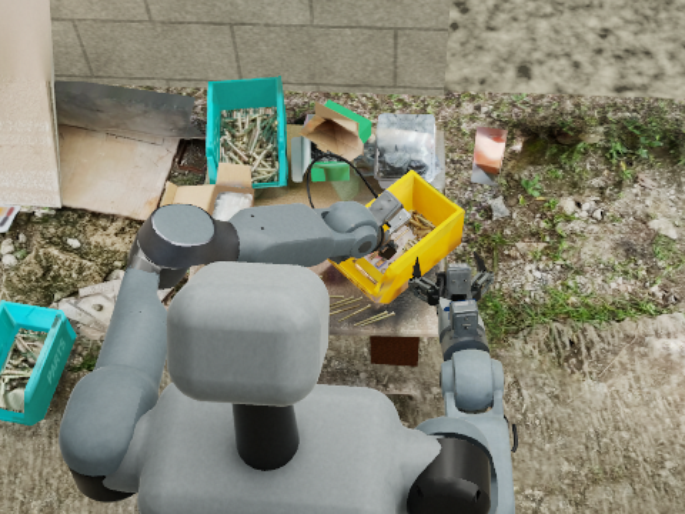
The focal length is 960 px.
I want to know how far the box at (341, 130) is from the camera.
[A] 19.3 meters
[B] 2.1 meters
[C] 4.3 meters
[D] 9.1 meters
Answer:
B
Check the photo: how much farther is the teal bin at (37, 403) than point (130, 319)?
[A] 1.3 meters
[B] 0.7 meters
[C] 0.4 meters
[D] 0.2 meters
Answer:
B
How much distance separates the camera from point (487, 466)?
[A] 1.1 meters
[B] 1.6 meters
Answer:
A
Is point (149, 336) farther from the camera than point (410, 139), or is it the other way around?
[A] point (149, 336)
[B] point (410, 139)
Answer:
B
